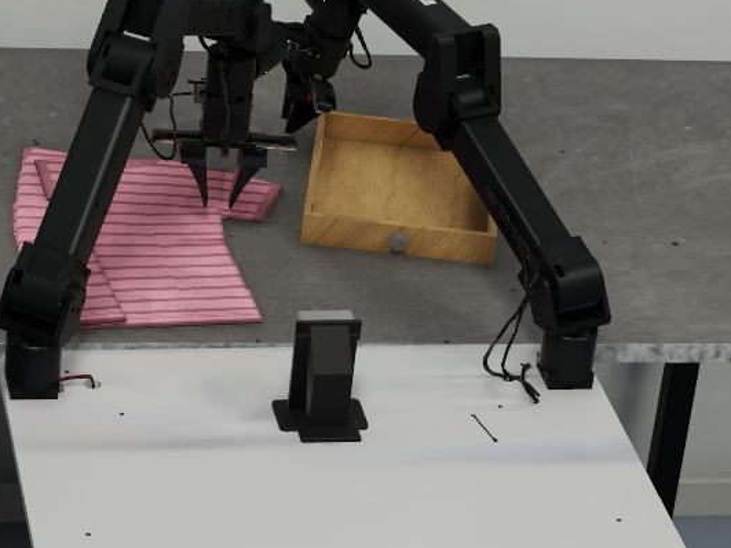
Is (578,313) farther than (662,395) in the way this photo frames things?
No

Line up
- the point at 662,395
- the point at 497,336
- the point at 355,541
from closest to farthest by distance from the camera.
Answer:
the point at 355,541
the point at 497,336
the point at 662,395

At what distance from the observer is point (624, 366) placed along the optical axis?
4548 millimetres

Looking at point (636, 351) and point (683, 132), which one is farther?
point (683, 132)

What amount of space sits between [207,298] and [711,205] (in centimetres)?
71.6

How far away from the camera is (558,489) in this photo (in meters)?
3.291

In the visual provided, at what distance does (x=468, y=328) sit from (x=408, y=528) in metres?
0.450

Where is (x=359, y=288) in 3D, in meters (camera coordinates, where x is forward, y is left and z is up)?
(3.648, 0.006, -0.017)

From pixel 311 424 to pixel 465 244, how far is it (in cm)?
46.1

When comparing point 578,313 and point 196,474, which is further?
point 578,313

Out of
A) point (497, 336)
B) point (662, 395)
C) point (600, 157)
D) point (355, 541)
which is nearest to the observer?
point (355, 541)

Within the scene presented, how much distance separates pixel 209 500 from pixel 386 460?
21.2 centimetres

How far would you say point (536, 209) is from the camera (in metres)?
3.490

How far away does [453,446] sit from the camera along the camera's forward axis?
3348 mm

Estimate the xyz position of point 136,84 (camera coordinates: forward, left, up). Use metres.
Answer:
(3.346, 0.245, 0.203)

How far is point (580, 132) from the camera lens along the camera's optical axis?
160.39 inches

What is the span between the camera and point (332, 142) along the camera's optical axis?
396.5 centimetres

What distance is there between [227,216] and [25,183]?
0.815ft

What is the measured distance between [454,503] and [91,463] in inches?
14.98

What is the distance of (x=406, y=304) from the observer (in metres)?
3.625

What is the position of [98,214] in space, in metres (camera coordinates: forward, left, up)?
(3.347, 0.287, 0.064)

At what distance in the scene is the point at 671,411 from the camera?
14.640 feet

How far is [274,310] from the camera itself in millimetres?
3582
